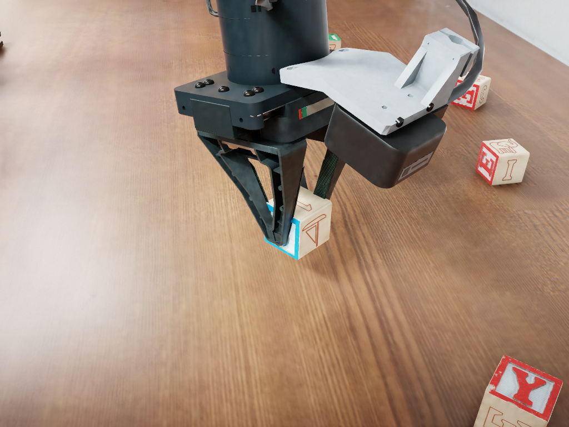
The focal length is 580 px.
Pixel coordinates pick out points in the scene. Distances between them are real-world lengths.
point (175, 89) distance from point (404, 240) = 215 millimetres.
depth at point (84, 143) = 555 millimetres.
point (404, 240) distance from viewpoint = 437 millimetres.
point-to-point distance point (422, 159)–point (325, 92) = 54 millimetres.
